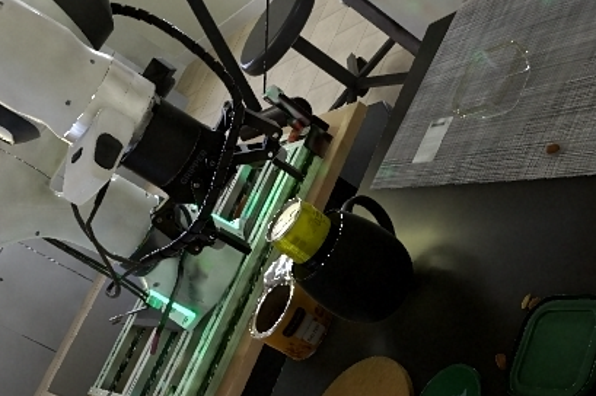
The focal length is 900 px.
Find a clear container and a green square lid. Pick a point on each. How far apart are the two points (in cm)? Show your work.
Clear container: at (483, 82), depth ~ 102.6 cm
Green square lid: at (570, 341), depth ~ 71.4 cm
Gap in the image plane ~ 25.1 cm
Depth gap = 102.6 - 71.4 = 31.2 cm
Straight-line distance = sqrt(gap in the image plane**2 + depth gap**2) = sqrt(25.1**2 + 31.2**2) = 40.0 cm
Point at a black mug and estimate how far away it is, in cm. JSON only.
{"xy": [353, 272], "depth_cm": 89.6}
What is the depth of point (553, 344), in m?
0.73
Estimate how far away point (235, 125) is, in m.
0.84
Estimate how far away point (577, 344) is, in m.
0.71
